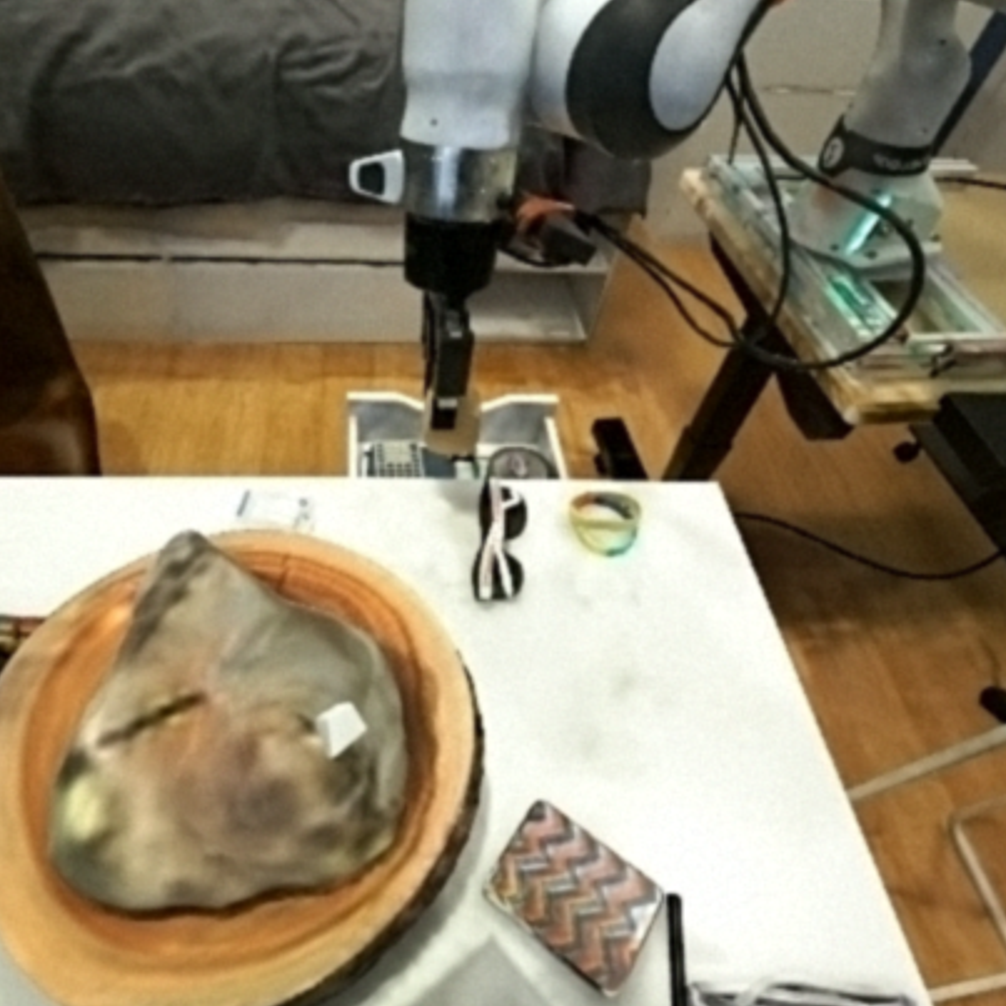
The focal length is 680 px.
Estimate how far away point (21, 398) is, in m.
1.12
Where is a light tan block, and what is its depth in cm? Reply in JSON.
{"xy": [458, 440], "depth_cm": 63.1}
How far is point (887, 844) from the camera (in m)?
1.25
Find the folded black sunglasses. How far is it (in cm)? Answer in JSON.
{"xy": [498, 527], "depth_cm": 64.1}
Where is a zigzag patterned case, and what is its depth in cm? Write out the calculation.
Location: (537, 882)
Edges: (541, 945), (612, 851)
Size in pixels = sqrt((612 - 541)**2 + (945 - 851)**2) = 118 px
True size ~ 8.1 cm
Depth = focal length * true size / size in pixels = 680 * 8.1 / 118 = 46.7 cm
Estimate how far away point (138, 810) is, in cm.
39.4
